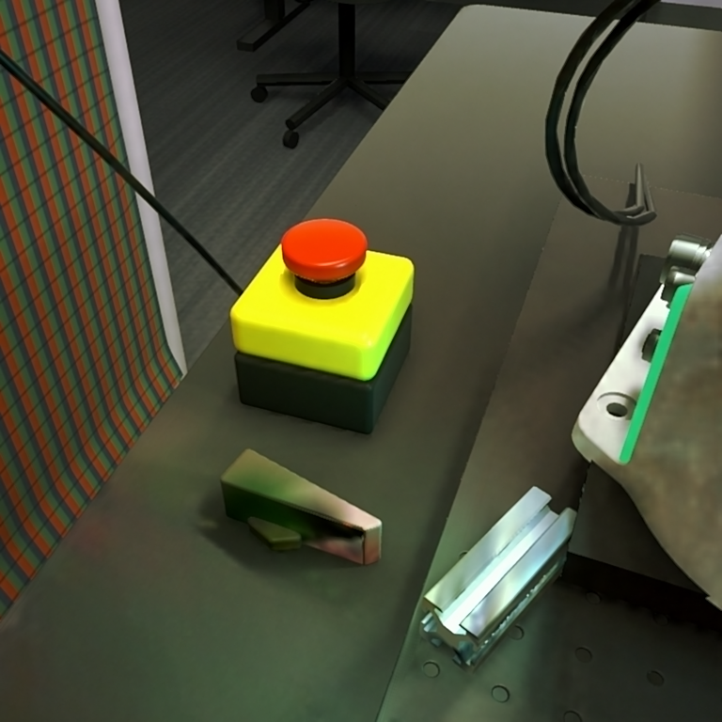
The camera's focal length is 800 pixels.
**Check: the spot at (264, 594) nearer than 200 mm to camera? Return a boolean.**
False

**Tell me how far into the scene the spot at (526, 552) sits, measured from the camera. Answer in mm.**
Approx. 300 mm

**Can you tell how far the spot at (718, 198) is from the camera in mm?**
Approx. 548 mm

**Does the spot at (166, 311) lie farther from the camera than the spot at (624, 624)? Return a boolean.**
True

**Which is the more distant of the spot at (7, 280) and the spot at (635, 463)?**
The spot at (7, 280)

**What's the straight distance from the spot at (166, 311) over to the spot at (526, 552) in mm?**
Approx. 1184 mm

